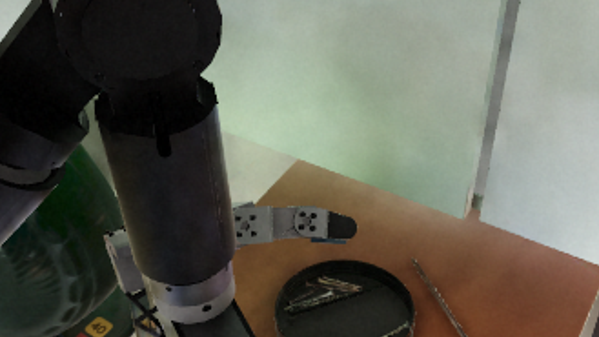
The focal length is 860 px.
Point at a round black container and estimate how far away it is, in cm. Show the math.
Position in the image: (355, 326)
Edges: (275, 317), (414, 317)
Span in the image = 414 - 275 = 139 px
True span: about 12.2 cm
Depth = focal length * true span / span in the image = 860 * 12.2 / 139 = 75.5 cm
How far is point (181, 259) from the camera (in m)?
0.393
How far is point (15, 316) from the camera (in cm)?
108.5
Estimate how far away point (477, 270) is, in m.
0.809
